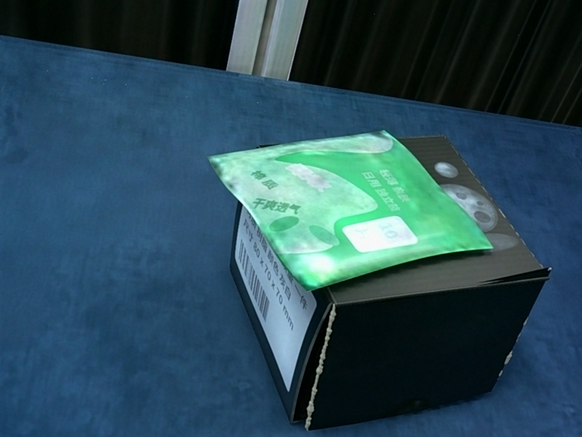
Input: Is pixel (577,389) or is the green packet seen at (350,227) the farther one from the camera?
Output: pixel (577,389)
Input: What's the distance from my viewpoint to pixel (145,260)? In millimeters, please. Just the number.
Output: 431
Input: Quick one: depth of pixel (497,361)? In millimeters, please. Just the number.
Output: 389
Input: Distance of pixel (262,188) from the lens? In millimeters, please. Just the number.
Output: 349
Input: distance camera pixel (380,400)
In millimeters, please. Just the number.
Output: 376
